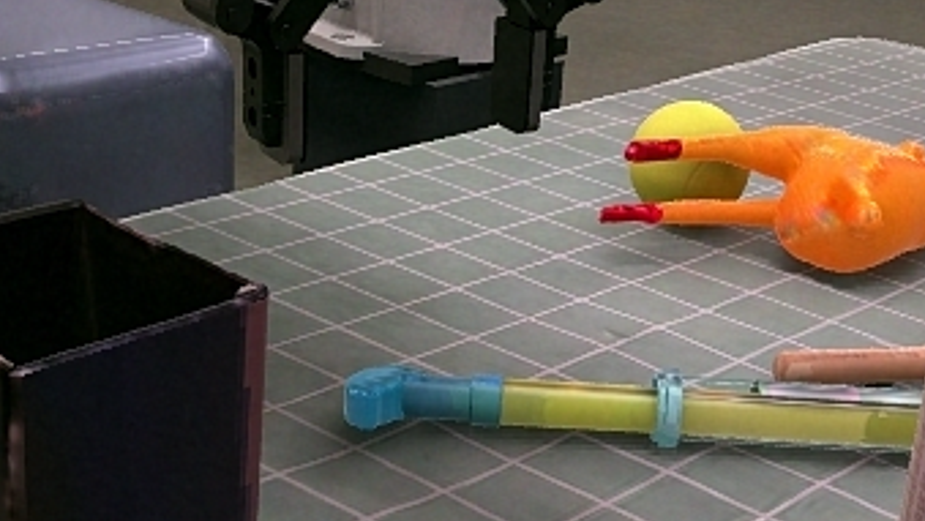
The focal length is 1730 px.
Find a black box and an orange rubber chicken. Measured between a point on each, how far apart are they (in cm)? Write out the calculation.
Black box: pixel (96, 475), depth ~ 51.7 cm
Orange rubber chicken: pixel (817, 216), depth ~ 88.2 cm
Offset across the image ~ 28.3 cm
Depth offset = 88.2 - 51.7 = 36.5 cm
Total distance = sqrt(offset across the image**2 + depth offset**2) = sqrt(28.3**2 + 36.5**2) = 46.2 cm
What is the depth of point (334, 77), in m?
1.25
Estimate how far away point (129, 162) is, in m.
1.10
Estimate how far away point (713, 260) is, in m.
0.91
